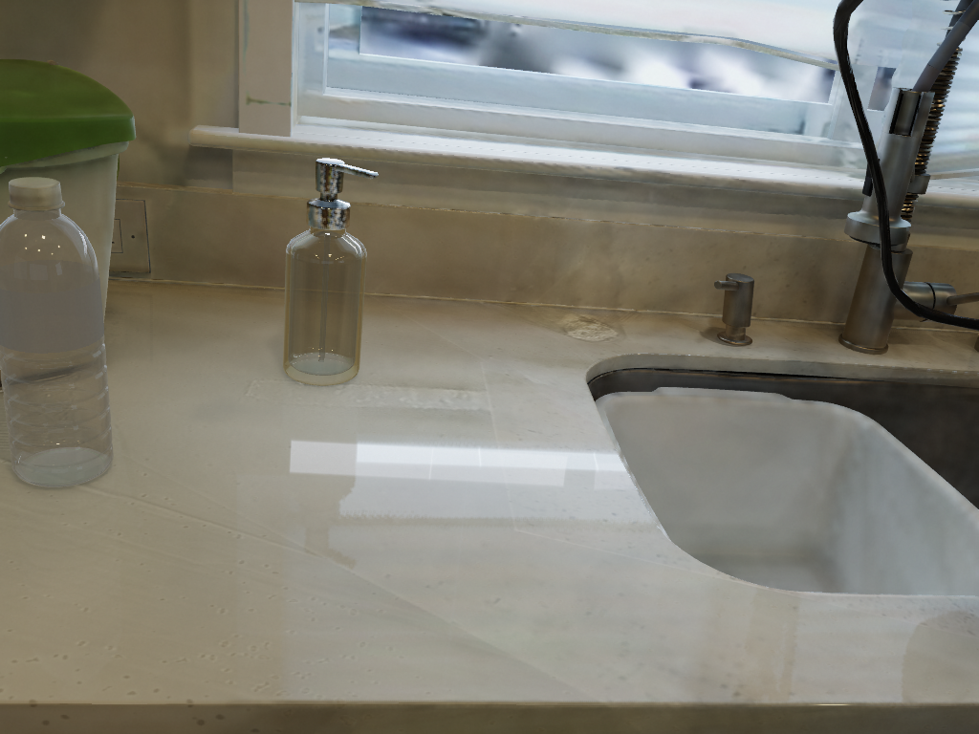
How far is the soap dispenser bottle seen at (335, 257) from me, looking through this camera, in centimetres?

76 cm

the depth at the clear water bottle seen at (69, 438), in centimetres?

60 cm

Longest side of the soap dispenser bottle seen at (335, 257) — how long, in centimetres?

13 cm

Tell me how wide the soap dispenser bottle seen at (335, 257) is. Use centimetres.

7 cm

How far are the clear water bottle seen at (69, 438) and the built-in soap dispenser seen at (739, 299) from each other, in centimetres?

68 cm

